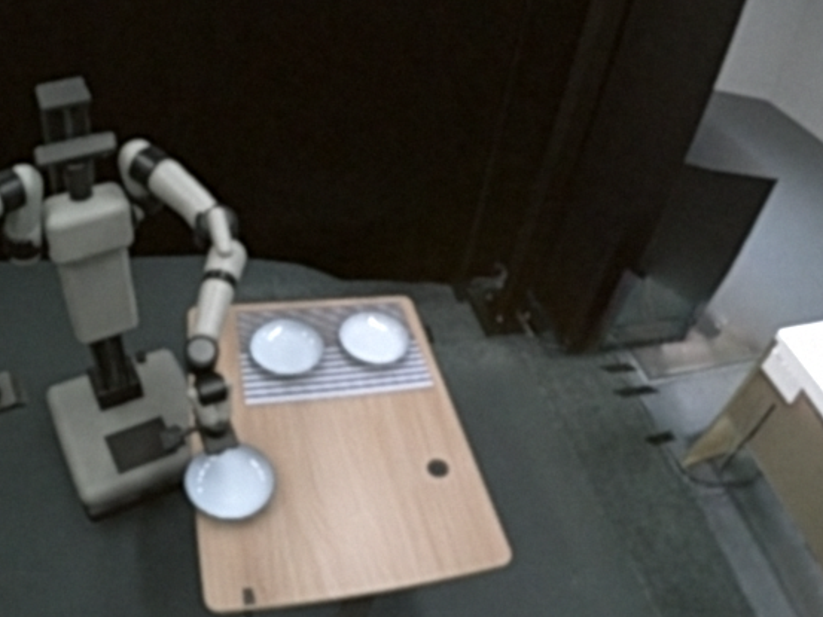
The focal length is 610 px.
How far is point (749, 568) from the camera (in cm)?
182.3
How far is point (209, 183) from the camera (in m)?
2.389
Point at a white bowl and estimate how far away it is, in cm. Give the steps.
Pixel: (386, 339)
Opposite edges: (339, 338), (410, 338)
Apparent size = 410 - 339 = 71 px
Actual size ≈ 17.9 cm
Depth = focal length · actual size / apparent size = 610 · 17.9 / 71 = 153.8 cm
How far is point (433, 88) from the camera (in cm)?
223.1
